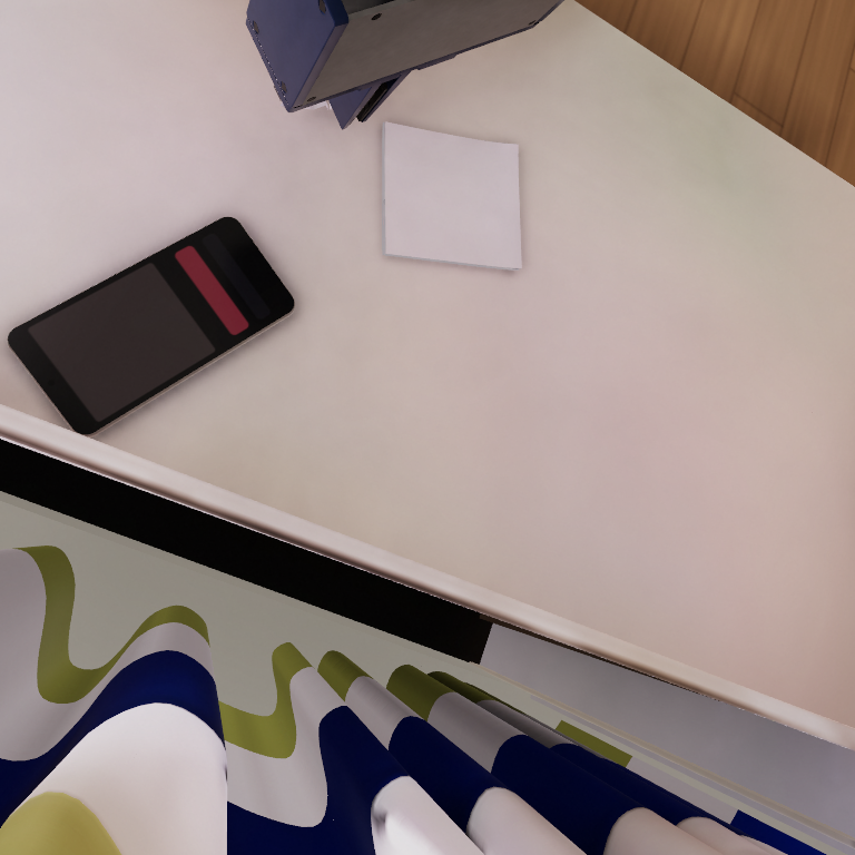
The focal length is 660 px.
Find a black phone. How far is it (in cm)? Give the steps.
Pixel: (174, 288)
Opposite edges: (41, 390), (262, 253)
Size in pixels = √((262 - 41)² + (390 - 253)²) = 260 px
True size ≈ 15.4 cm
Distance = focal length · true size / size in pixels = 660 · 15.4 / 260 = 39.1 cm
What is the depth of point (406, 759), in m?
0.524
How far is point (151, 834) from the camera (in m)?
0.228
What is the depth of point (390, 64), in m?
0.307
